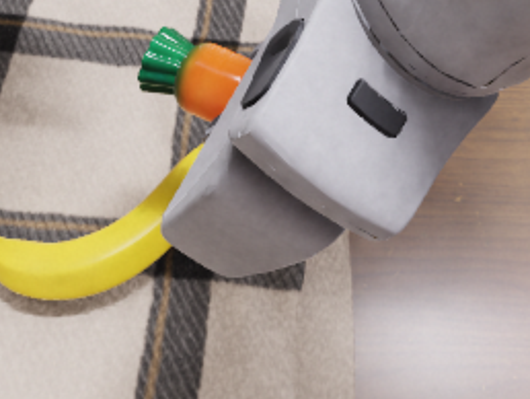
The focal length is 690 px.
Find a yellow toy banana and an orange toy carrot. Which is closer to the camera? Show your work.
Yellow toy banana: at (93, 262), depth ≈ 40.9 cm
Orange toy carrot: at (179, 66), depth ≈ 34.9 cm
Compare the depths: 34.9 < 40.9
Closer to the camera: orange toy carrot
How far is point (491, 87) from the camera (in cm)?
22.2
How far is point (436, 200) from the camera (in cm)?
49.8
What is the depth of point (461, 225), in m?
0.49
